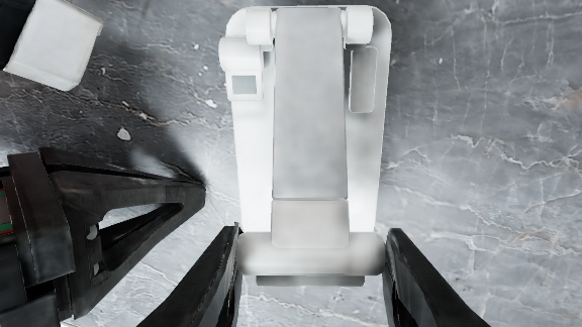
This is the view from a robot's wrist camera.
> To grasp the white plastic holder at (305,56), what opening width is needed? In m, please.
0.065 meters.
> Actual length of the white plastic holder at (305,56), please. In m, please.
0.094 meters.
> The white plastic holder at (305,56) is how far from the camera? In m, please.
0.114 meters.
